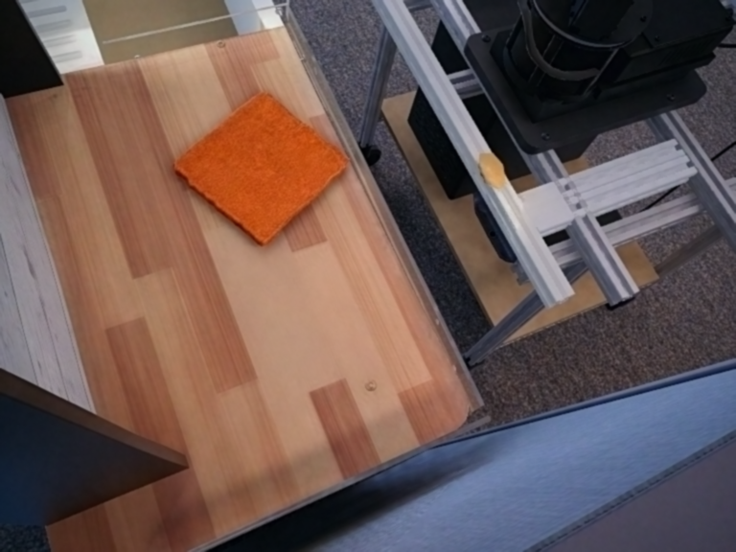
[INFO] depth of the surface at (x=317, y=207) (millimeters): 506
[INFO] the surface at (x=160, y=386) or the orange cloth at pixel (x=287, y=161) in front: surface at (x=160, y=386)
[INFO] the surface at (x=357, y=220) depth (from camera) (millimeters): 506
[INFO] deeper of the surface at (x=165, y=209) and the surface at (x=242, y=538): surface at (x=242, y=538)
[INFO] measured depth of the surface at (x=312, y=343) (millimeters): 461
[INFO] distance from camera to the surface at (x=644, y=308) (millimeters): 1126
